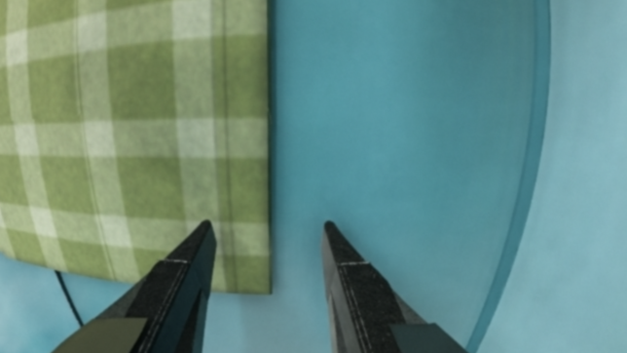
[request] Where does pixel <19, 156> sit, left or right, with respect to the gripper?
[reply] left
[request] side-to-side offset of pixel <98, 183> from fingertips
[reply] left: 6.9 cm
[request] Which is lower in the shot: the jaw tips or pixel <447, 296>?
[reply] pixel <447, 296>
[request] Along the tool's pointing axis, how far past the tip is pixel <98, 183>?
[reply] 1.4 cm
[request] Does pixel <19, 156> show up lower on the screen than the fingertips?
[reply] no
